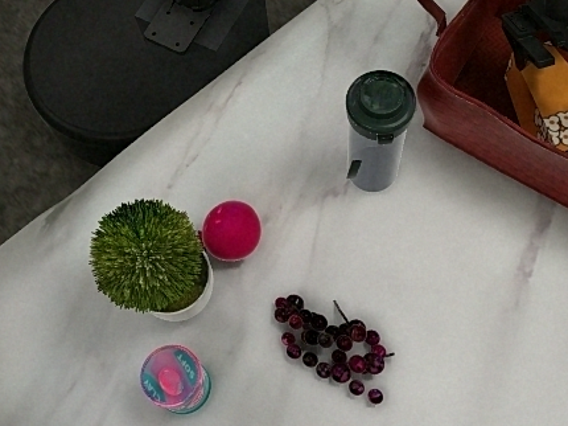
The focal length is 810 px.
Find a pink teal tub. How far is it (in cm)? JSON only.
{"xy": [175, 371], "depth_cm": 89.6}
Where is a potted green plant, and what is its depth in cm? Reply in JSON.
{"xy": [155, 236], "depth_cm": 83.6}
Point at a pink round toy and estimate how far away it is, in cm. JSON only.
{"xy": [235, 220], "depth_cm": 98.3}
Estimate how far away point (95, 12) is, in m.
1.811
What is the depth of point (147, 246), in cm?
82.8
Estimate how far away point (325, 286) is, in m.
1.019
